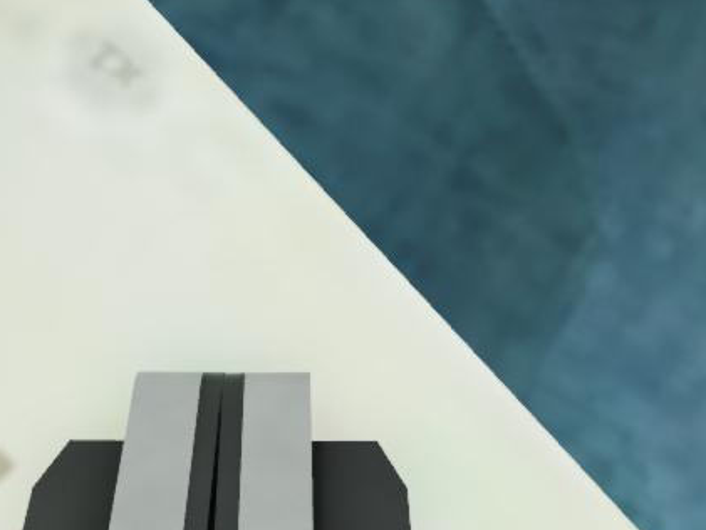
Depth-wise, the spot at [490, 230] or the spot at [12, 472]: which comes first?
Of the spot at [490, 230] and the spot at [12, 472], the one in front from the camera's view is the spot at [12, 472].
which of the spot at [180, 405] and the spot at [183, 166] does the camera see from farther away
Of the spot at [180, 405] and the spot at [183, 166], the more remote from the camera is the spot at [183, 166].
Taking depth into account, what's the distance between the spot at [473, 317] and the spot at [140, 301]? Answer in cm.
distance from the spot at [473, 317] to the spot at [140, 301] is roughly 21.6 centimeters
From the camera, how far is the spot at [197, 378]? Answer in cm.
The spot at [197, 378] has a depth from the camera of 10.2 centimeters.
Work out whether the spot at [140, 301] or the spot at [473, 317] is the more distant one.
Of the spot at [140, 301] and the spot at [473, 317], the one sitting further away is the spot at [473, 317].
